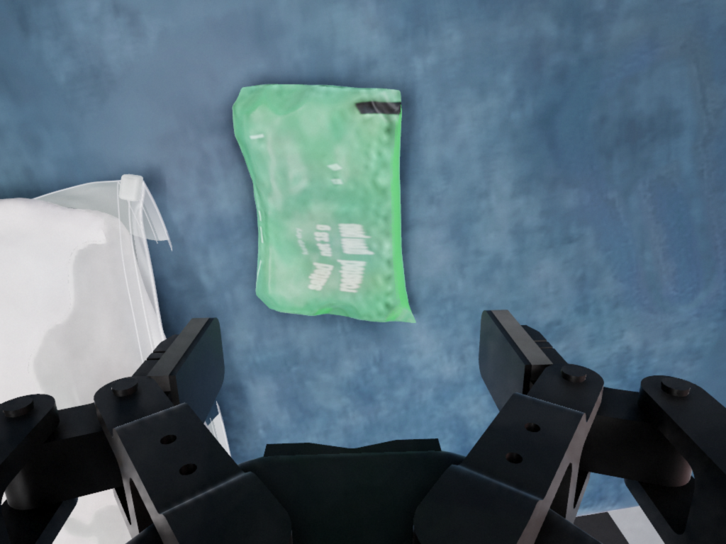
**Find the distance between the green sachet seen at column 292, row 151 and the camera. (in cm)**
18.7 cm

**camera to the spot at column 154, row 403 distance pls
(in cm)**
9.7 cm

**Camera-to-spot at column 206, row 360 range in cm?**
13.3 cm

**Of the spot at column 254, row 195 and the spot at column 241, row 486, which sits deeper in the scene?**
The spot at column 254, row 195

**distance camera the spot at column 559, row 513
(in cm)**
8.6 cm

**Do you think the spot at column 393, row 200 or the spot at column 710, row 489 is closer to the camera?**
The spot at column 710, row 489

